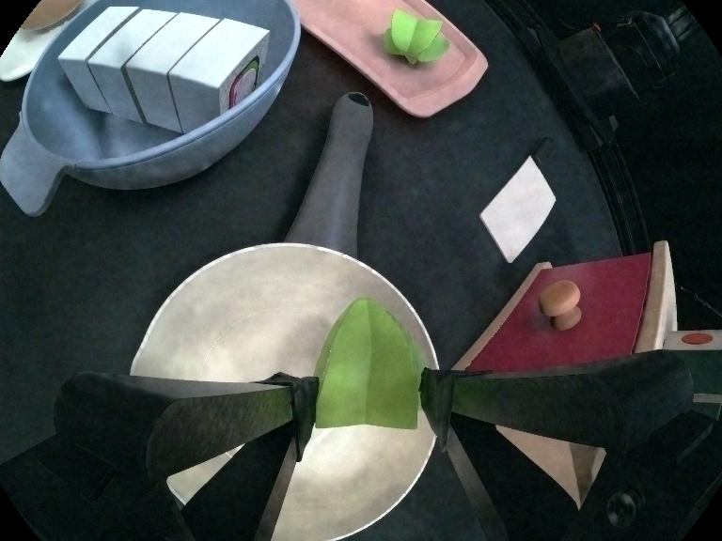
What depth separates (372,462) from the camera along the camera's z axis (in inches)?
4.40

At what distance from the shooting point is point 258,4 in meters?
0.09

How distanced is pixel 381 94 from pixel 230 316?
15.7 centimetres

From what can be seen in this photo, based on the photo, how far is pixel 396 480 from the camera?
3.89 inches

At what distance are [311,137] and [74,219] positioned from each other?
0.429ft

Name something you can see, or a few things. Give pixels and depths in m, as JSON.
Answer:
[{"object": "cleaver", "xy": [509, 230], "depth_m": 0.188}, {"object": "white sushi slice", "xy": [141, 68], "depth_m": 0.061}, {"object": "green toy", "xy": [422, 37], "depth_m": 0.141}, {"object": "star fruit", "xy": [355, 358], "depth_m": 0.091}]

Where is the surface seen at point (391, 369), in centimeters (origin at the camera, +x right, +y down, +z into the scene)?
(1.0, 3.2, 8.9)

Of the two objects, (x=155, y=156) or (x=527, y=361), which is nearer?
(x=155, y=156)

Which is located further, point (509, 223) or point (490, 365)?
point (509, 223)

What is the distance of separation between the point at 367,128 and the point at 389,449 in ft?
0.50

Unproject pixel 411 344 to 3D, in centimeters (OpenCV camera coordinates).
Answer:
(1.9, 2.8, 10.6)

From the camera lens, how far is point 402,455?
10.8 centimetres

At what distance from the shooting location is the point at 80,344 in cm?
8.5

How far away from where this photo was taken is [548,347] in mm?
118

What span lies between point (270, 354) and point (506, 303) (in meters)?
0.16

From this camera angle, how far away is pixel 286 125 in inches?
5.33

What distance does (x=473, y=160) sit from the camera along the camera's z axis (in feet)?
0.61

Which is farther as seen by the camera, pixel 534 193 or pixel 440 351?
pixel 534 193
